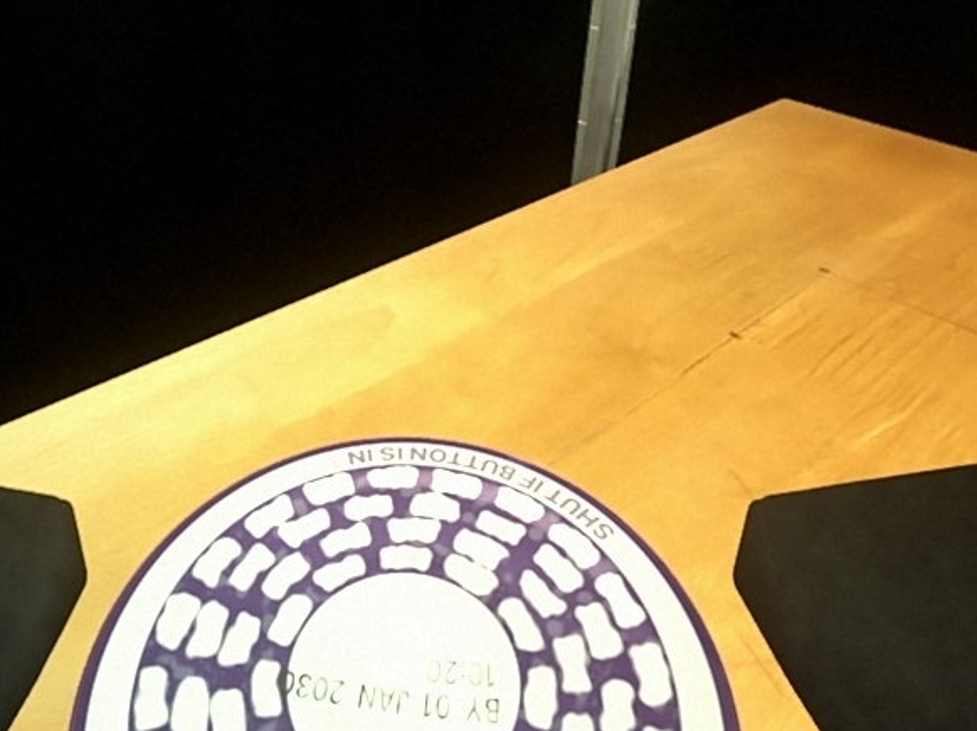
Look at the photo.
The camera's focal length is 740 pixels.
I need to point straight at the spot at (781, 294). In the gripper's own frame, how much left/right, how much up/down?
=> right: 7.5 inches and down: 3.4 inches
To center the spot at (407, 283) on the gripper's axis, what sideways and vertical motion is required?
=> right: 0.2 inches and down: 3.3 inches
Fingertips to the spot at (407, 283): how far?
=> approximately 11.8 inches
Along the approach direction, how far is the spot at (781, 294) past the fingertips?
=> approximately 10.8 inches
